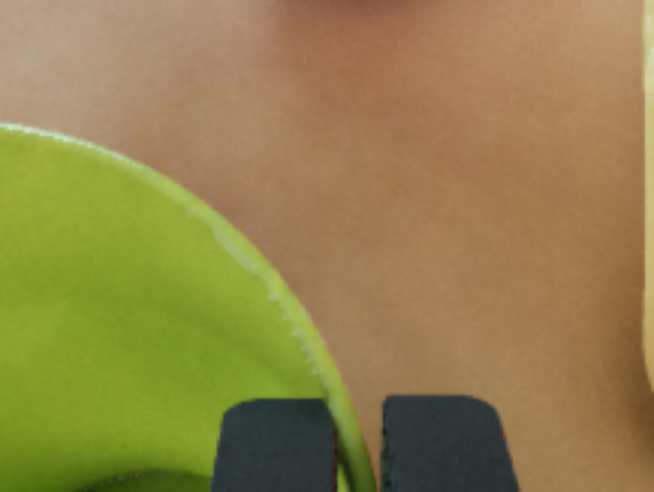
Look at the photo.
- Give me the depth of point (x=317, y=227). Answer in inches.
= 7.2
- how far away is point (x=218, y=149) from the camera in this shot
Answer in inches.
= 7.6
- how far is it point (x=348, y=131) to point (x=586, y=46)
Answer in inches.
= 1.8
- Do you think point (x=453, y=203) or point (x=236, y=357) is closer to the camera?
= point (x=236, y=357)
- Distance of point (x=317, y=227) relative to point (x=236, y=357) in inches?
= 3.4
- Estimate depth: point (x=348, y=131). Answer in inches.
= 7.5
